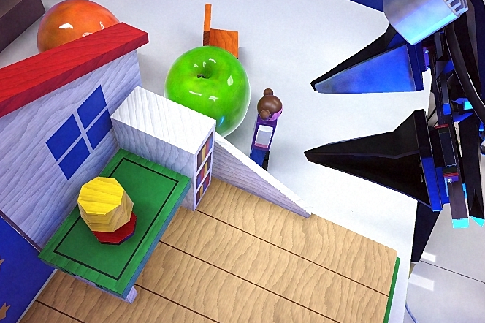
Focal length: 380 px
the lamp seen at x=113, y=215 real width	2 cm.
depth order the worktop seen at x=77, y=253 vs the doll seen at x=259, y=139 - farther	The doll.
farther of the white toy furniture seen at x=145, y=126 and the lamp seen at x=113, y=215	The white toy furniture.
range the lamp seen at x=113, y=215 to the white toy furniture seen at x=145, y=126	5 cm.
